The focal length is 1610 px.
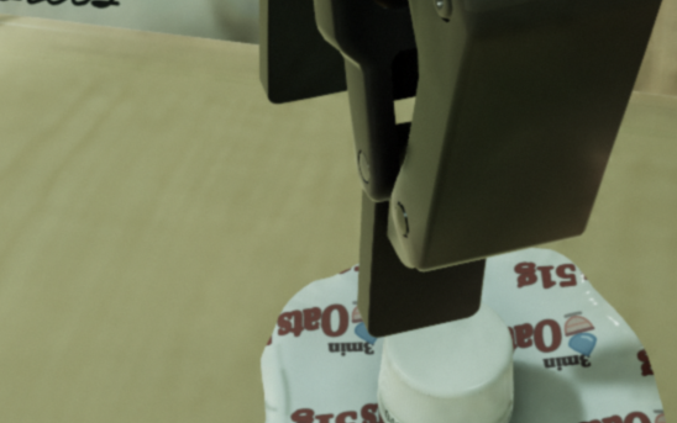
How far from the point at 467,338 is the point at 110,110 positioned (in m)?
0.24

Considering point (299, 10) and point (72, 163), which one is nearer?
point (299, 10)

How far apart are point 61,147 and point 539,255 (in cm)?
20.9

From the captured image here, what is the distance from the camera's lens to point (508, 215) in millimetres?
233

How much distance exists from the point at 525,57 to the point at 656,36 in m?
1.56

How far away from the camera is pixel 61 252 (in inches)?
20.83

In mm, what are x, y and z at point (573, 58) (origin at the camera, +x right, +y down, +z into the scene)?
(30, -20, 208)

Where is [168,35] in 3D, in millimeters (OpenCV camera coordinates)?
(-64, -66, 601)

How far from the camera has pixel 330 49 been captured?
330mm

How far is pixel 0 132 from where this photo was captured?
1.856 ft

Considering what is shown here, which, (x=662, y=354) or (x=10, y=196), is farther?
(x=10, y=196)

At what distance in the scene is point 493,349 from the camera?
1.213ft

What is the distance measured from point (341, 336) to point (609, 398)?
6.7cm

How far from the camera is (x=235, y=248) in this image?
529 millimetres

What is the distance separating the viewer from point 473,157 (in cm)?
21.9

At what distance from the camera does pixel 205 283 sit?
1.706 ft

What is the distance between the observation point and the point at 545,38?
203mm

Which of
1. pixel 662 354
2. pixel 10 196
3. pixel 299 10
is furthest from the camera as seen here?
pixel 10 196

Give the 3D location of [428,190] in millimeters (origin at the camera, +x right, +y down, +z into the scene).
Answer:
(13, -3, 226)

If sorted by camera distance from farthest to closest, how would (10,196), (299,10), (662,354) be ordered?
(10,196)
(662,354)
(299,10)

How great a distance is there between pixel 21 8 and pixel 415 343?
0.38 metres

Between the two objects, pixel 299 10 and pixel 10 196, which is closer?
pixel 299 10

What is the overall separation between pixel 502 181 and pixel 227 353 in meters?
0.28
